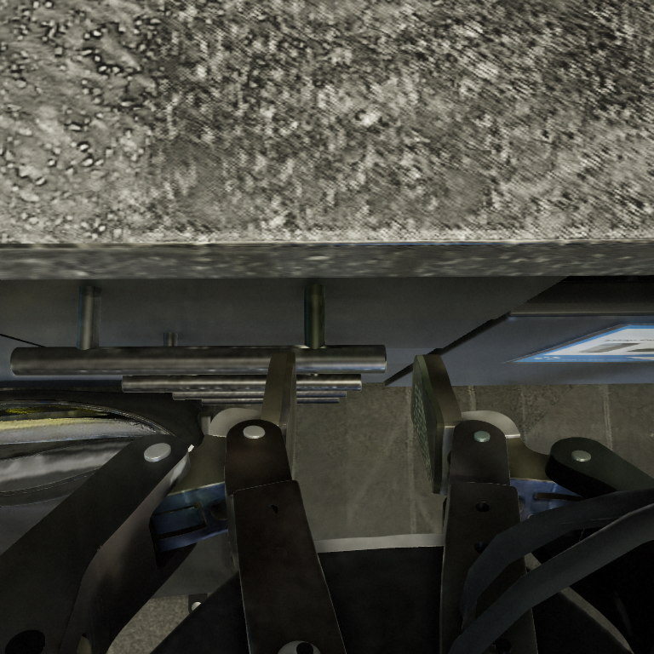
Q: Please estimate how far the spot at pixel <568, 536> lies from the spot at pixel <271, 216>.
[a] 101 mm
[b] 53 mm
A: a
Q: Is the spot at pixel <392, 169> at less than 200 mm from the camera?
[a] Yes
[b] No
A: a
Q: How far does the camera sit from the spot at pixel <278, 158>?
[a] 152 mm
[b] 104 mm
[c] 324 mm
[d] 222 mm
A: a
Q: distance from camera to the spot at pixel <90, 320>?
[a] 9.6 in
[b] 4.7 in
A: a
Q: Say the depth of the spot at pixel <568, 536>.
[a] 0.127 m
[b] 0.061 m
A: a
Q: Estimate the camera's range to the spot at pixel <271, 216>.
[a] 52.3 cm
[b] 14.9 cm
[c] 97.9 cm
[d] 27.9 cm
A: b
